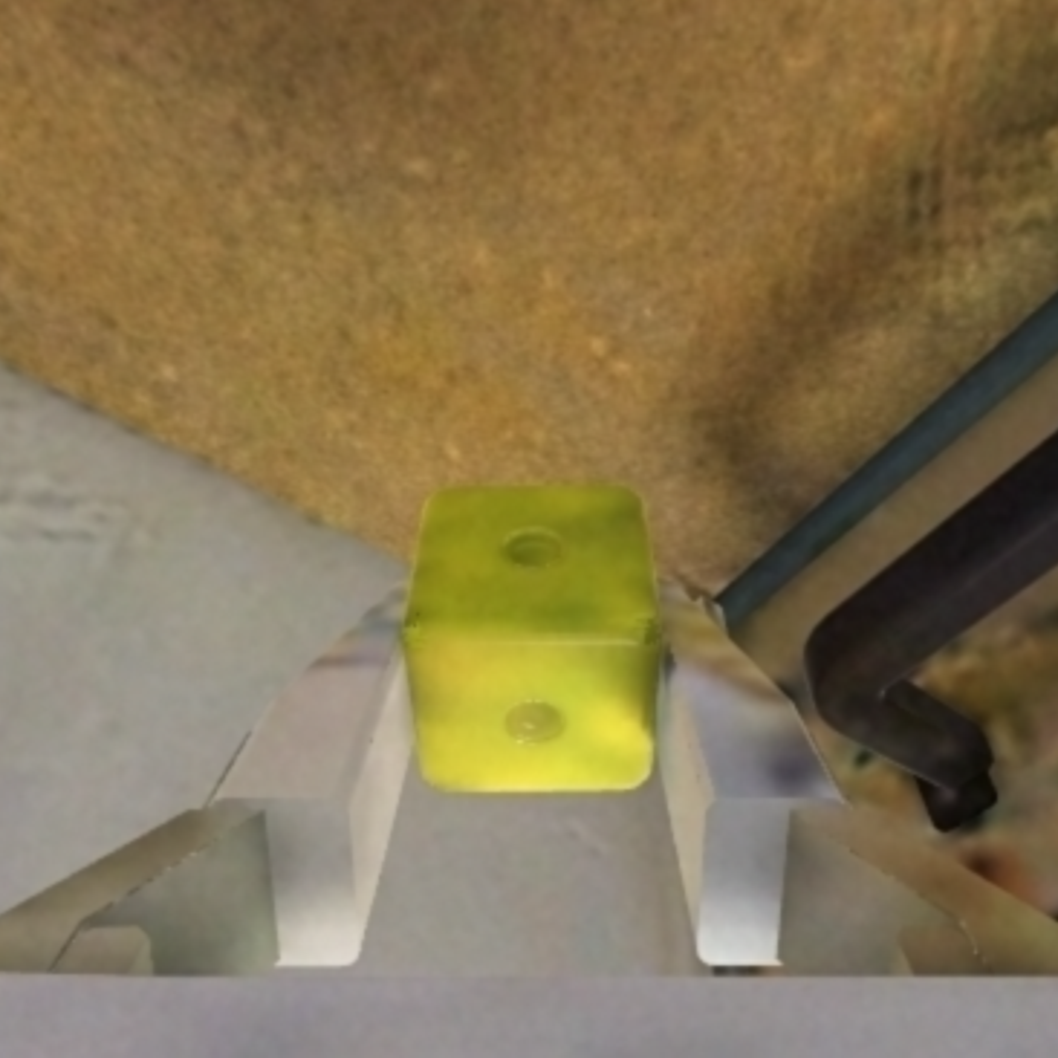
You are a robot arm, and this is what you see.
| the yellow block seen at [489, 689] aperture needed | 1.4 inches |
